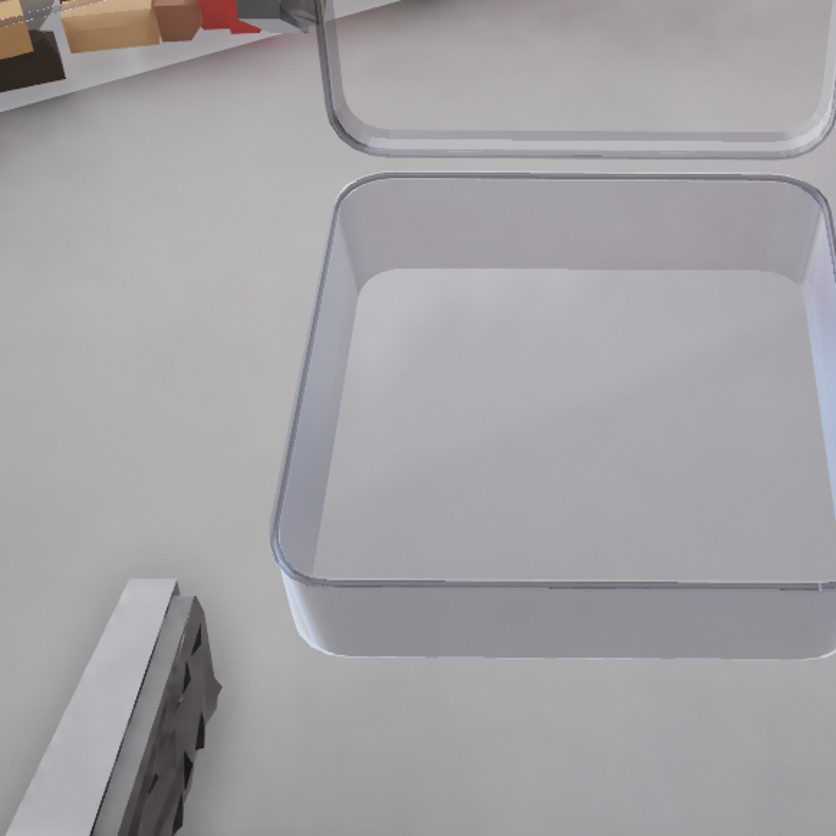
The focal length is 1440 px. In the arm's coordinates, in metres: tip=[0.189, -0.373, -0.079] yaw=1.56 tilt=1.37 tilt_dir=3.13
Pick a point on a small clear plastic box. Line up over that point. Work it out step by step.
Small clear plastic box: pixel (683, 384)
Spot straight below the gripper: (587, 747)
Gap right in the picture ≈ 0.011 m
Gap up in the picture ≈ 0.031 m
Picture right, in the arm's axes = (cos(yaw), sin(yaw)) = (cos(1.56), sin(1.56)) = (0.011, 1.000)
Picture up, in the arm's axes = (-sin(yaw), cos(yaw)) = (-1.000, 0.011)
Move = gap right · picture right + gap up · picture up = 0.011 · (0.011, 1.000) + 0.031 · (-1.000, 0.011) = (-0.031, 0.011) m
Target = tip + move = (0.189, -0.373) + (-0.031, 0.011) = (0.158, -0.362) m
Length of the move = √((-0.031)² + 0.011²) = 0.033 m
Lined up before moving (within 0.02 m)? 0.033 ≥ 0.02, so no
